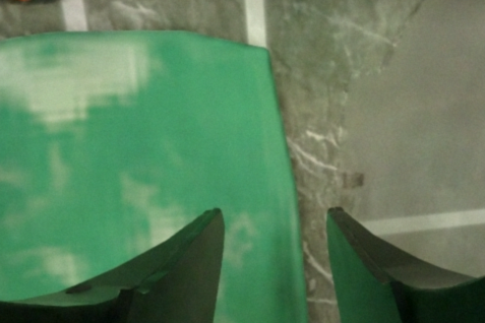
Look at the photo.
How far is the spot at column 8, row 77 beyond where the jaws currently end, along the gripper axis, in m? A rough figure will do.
about 0.09 m
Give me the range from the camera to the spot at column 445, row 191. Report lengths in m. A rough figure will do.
about 0.26 m
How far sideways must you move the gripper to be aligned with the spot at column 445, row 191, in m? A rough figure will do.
right 0.12 m
